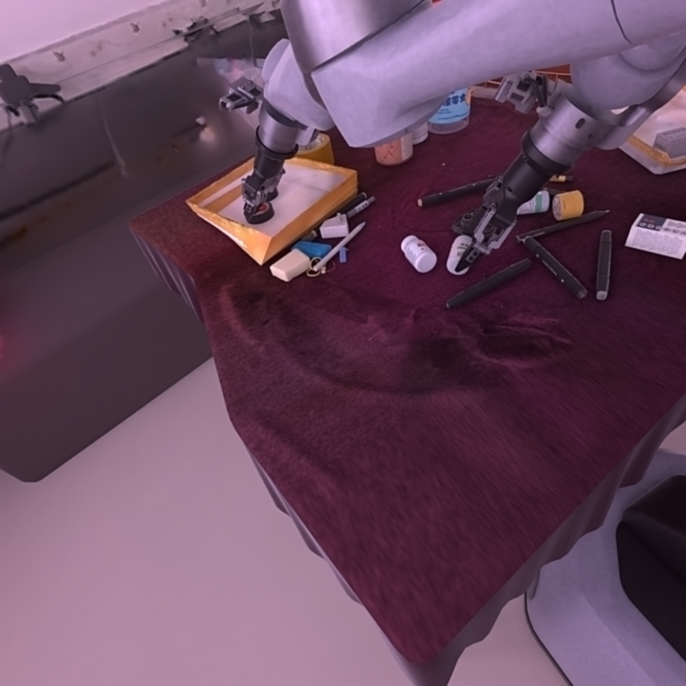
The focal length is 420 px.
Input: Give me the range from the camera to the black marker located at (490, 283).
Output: 23.8 in
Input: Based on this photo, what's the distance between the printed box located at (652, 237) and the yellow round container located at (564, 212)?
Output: 5.0 in
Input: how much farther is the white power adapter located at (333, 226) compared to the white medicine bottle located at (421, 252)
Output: 4.6 in
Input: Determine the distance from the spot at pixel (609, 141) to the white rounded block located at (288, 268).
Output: 18.3 in
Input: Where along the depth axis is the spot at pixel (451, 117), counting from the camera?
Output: 37.1 in
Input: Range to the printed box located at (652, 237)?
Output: 23.2 in
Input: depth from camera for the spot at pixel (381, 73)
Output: 10.1 in
